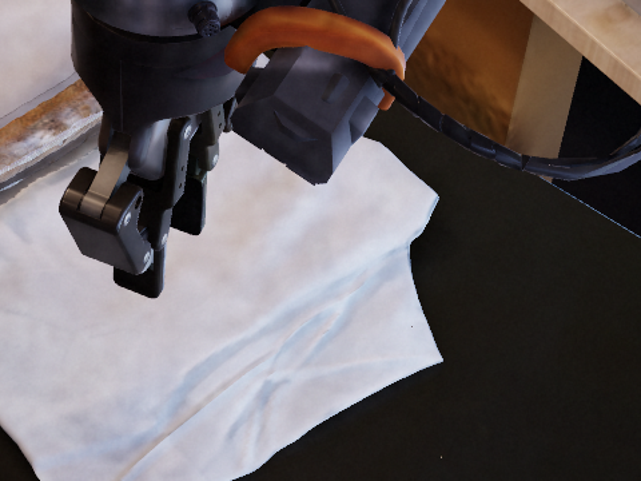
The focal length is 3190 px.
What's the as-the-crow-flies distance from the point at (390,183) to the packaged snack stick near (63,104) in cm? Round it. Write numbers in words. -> Seventeen centimetres.
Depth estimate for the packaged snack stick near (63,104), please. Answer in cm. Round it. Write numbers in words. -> One hundred sixty-four centimetres.
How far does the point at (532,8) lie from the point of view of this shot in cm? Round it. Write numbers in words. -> One hundred seventy-nine centimetres.
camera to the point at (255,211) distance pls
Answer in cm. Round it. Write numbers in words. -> One hundred sixty-two centimetres.
